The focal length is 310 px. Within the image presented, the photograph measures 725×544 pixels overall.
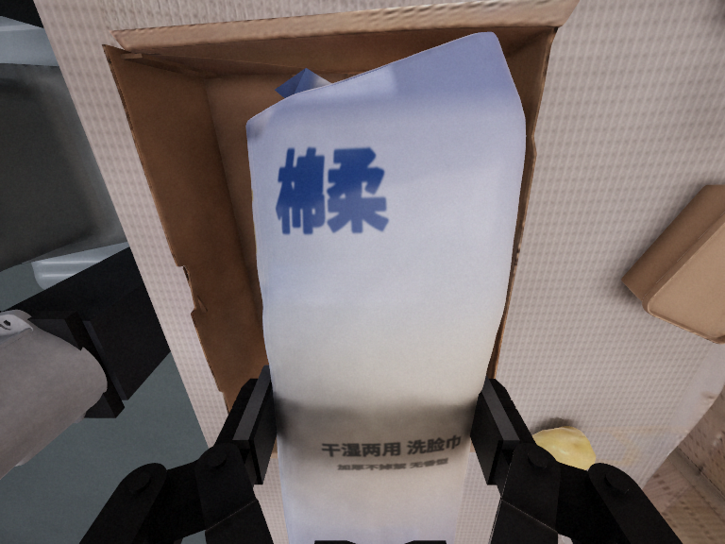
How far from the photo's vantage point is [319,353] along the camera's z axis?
0.336 feet

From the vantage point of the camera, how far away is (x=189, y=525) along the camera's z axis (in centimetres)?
8.7

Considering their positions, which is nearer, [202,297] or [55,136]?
[202,297]

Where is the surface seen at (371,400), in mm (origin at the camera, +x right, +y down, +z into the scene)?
(3, 45, 108)

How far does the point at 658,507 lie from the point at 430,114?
1.12 metres

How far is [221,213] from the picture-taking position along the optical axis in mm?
295

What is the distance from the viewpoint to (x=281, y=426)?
11.8 cm

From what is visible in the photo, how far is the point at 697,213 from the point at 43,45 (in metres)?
1.00

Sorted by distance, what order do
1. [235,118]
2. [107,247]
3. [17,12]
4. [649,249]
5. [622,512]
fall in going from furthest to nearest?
[107,247]
[17,12]
[649,249]
[235,118]
[622,512]

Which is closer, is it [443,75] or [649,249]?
[443,75]

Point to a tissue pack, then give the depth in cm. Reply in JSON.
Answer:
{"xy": [372, 277], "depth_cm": 9.3}

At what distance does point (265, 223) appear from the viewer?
9.4 cm

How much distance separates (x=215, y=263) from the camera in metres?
0.28

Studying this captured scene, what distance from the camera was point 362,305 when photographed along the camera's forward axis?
95 millimetres

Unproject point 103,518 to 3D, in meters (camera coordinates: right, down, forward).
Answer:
(-0.063, 0.060, 0.075)

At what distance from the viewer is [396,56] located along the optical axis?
215 millimetres

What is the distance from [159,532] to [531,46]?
278mm

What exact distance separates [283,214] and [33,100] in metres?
0.54
